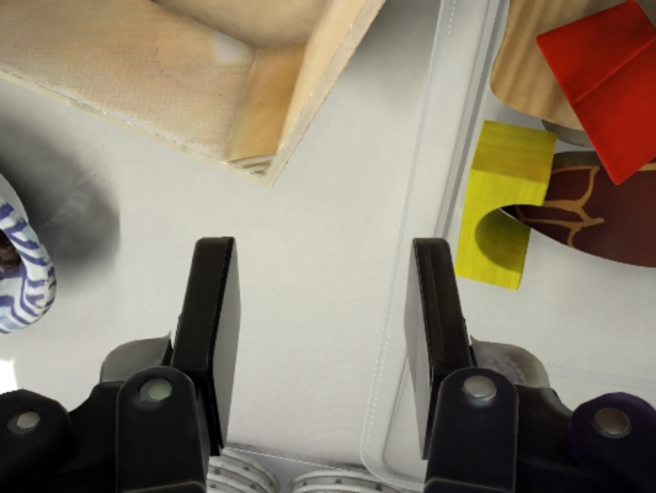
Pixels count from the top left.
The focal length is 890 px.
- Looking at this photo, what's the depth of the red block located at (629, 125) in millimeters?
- 271 mm
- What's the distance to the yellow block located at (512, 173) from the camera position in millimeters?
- 316 mm
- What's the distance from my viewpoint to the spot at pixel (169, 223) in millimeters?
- 422 mm
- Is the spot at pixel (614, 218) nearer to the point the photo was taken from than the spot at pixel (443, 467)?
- no
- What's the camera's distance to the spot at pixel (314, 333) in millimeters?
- 476 mm
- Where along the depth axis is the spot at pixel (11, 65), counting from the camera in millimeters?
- 275 mm
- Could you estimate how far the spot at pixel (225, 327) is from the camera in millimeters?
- 158 mm
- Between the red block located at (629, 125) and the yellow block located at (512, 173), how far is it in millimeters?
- 54 mm
